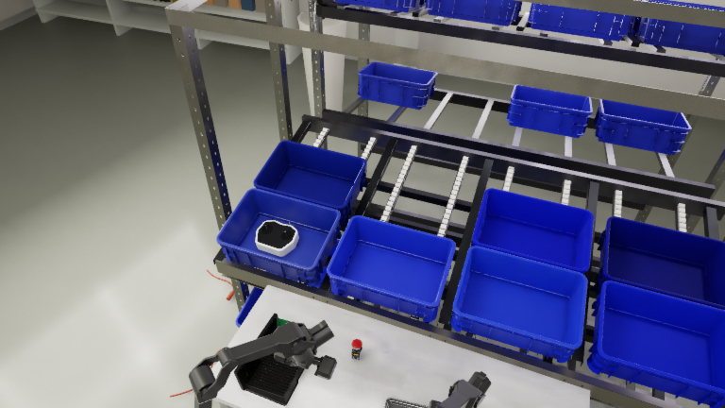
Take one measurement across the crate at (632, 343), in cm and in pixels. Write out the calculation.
Actual span ~ 31.3 cm
Edge pixels: (649, 387), (673, 296)
Apparent span = sqrt((673 - 649)**2 + (387 - 296)**2) = 94 px
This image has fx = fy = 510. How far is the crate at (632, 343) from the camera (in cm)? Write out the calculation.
Distance = focal length * actual span / apparent span = 510 * 31.3 / 94 = 169.8 cm
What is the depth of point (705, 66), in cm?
202.3
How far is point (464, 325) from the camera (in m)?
1.77
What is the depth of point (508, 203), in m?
2.08
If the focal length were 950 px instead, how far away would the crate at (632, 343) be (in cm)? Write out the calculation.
Distance = focal length * actual span / apparent span = 950 * 31.3 / 94 = 316.3 cm
